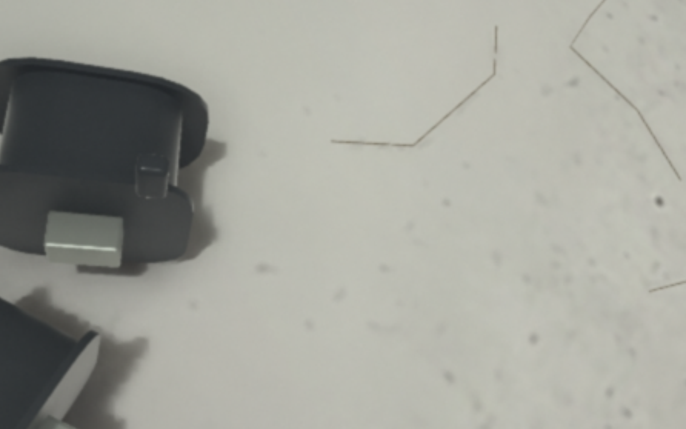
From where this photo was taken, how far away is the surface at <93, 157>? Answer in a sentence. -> The distance between the camera and the surface at <93, 157> comes out to 102 mm.
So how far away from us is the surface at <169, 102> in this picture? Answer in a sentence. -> Seen from the camera, the surface at <169, 102> lies at a depth of 111 mm.
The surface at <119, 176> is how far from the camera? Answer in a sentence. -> The distance between the lens and the surface at <119, 176> is 100 mm.
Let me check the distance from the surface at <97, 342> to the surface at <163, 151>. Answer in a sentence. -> Going straight from the surface at <97, 342> to the surface at <163, 151> covers 28 mm.
